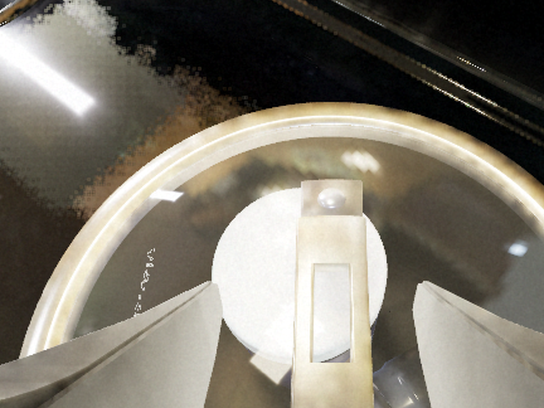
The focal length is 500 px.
| camera range gap the surface at <466, 106> over the surface at <179, 372> | 23.5 centimetres |
| which nearer the surface at <419, 59> vs the surface at <169, 13> | the surface at <419, 59> |
| the surface at <394, 66> depth from viewpoint | 35.1 centimetres |
| the surface at <346, 239> rearward offset from the surface at <485, 357> | 4.3 centimetres |
| estimated 3D distance, the surface at <485, 357> to the surface at <466, 106> | 29.0 centimetres |
